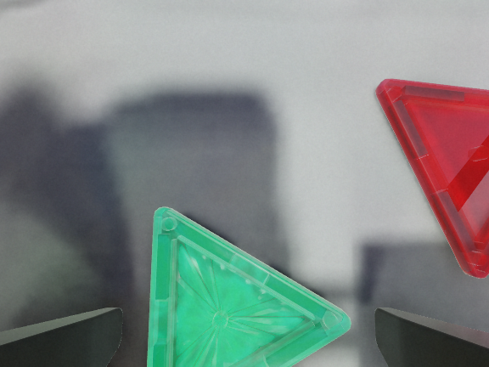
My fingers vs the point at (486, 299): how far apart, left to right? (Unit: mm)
It's 79 mm to the right.
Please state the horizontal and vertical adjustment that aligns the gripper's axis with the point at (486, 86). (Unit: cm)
The alignment correction needed for the point at (486, 86) in the tool frame is 8.7 cm to the right and 8.0 cm up.
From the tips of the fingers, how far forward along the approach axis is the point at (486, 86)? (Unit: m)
About 0.009 m.
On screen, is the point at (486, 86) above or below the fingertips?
In the image, the point at (486, 86) is above the fingertips.
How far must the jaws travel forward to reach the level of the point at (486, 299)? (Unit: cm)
Approximately 0.9 cm.
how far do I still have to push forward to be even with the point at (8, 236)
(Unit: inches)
0.4 in ahead.
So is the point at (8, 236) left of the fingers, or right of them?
Should be left.
